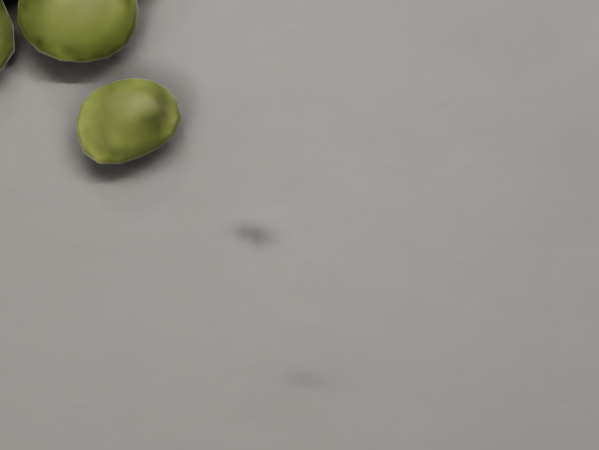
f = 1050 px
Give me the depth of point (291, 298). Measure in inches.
7.7 inches
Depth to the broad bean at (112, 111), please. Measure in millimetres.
189 millimetres
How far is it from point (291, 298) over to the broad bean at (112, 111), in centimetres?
4.8 centimetres
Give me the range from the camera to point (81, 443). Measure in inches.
7.6 inches
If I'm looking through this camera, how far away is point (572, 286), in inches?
7.8 inches
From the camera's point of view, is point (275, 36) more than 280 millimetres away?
no
